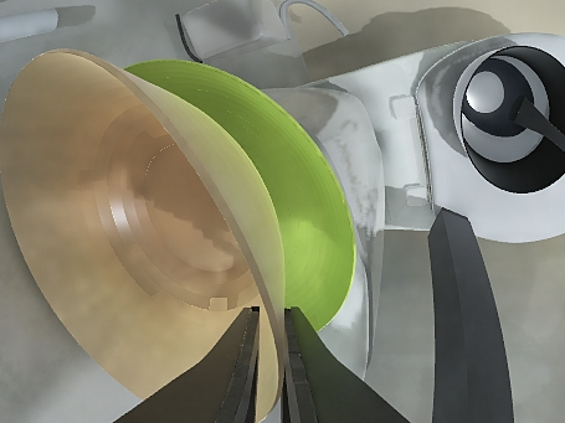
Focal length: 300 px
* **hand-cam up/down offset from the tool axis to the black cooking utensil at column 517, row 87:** 11.9 centimetres up
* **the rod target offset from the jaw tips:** 16.1 centimetres to the left, 13.5 centimetres up, 7.7 centimetres forward
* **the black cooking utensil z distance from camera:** 26.5 centimetres
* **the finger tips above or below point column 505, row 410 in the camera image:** above
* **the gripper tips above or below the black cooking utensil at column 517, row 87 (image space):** below
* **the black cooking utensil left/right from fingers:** 32.1 centimetres to the right
